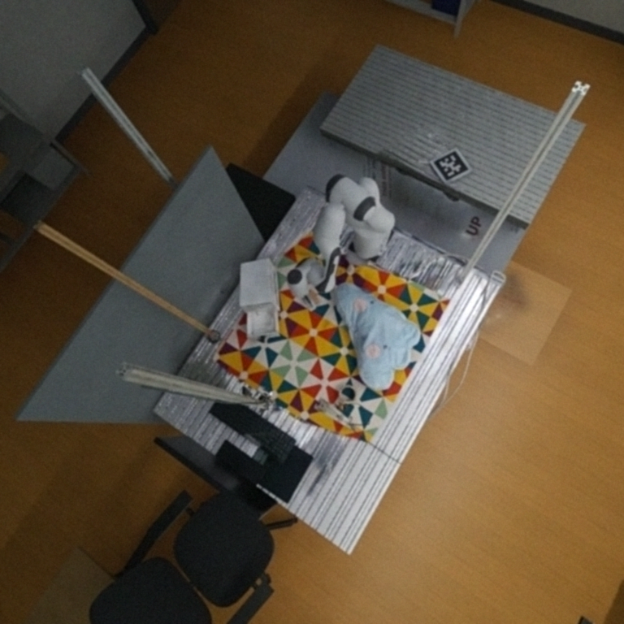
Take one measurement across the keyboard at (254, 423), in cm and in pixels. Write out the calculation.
Physical size ~ 13.1 cm
Endpoints: (245, 438), (260, 416)
Size in pixels = sqrt((260 - 245)**2 + (438 - 416)**2) = 27 px
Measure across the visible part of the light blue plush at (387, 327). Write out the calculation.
Physical size ~ 30.6 cm
Endpoints: (351, 340), (409, 320)
Size in pixels = sqrt((409 - 351)**2 + (340 - 320)**2) = 61 px
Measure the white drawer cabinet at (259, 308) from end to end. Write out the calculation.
Physical size ~ 41.9 cm
Endpoints: (256, 260), (262, 342)
Size in pixels = sqrt((262 - 256)**2 + (342 - 260)**2) = 82 px
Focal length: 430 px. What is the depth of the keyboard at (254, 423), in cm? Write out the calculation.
Distance from the camera = focal length * physical size / size in pixels = 430 * 13.1 / 27 = 208.6 cm
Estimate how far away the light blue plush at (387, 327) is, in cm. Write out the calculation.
Distance from the camera = focal length * physical size / size in pixels = 430 * 30.6 / 61 = 215.7 cm
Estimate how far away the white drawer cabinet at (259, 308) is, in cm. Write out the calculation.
Distance from the camera = focal length * physical size / size in pixels = 430 * 41.9 / 82 = 219.7 cm
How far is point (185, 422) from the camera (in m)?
2.210
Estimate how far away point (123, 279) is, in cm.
143.7
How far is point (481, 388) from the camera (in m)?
2.782
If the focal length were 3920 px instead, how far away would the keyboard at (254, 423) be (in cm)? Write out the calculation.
Distance from the camera = focal length * physical size / size in pixels = 3920 * 13.1 / 27 = 1901.9 cm
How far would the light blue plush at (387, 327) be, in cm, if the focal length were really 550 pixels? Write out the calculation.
Distance from the camera = focal length * physical size / size in pixels = 550 * 30.6 / 61 = 275.9 cm
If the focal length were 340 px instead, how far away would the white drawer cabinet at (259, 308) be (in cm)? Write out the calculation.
Distance from the camera = focal length * physical size / size in pixels = 340 * 41.9 / 82 = 173.7 cm
